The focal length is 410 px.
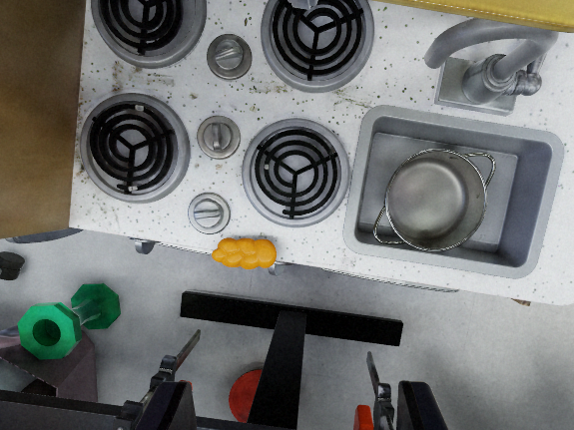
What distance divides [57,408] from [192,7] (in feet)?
1.545

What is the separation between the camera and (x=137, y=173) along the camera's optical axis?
535mm

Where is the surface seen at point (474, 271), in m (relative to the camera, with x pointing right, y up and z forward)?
(0.244, -0.074, 0.514)

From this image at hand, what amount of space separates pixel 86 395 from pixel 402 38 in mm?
1126

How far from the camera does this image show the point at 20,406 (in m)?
0.423

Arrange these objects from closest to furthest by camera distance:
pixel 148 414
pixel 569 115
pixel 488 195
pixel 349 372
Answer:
pixel 148 414 → pixel 569 115 → pixel 488 195 → pixel 349 372

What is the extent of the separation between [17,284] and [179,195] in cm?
89.8

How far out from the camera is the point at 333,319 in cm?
107.1

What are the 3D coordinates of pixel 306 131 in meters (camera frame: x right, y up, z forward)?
(0.026, 0.101, 0.516)

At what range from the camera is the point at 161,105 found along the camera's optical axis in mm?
523

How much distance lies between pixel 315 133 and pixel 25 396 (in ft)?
1.421

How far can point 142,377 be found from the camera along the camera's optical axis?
1.159 meters

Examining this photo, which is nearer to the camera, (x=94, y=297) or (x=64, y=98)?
(x=64, y=98)

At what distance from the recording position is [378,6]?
50.6 centimetres

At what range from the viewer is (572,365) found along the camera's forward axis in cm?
106.5

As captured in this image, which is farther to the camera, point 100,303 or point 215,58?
point 100,303

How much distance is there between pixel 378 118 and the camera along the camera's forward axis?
0.513 metres
